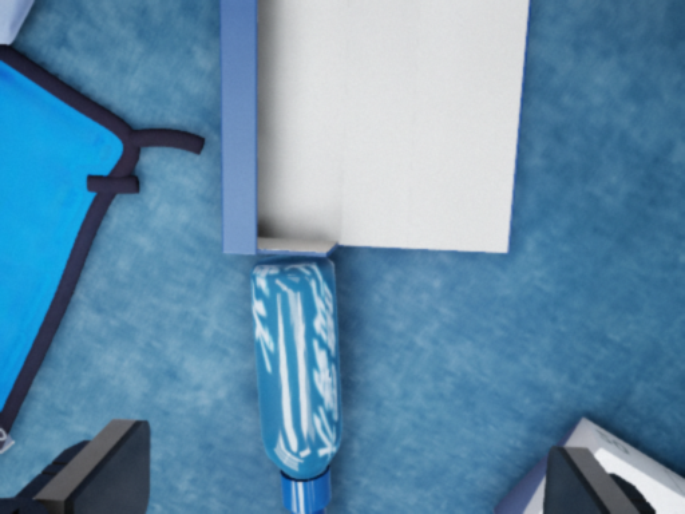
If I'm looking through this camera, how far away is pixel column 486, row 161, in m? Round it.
About 0.32 m from the camera.
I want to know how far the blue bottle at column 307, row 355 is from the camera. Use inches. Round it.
Looks like 12 in.
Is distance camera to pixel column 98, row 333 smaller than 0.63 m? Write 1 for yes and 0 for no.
1
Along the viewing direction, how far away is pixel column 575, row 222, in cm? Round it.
Close to 33 cm.
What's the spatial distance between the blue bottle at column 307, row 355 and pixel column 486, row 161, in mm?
About 129 mm apart.
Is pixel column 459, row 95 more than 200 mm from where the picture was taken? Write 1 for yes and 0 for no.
1
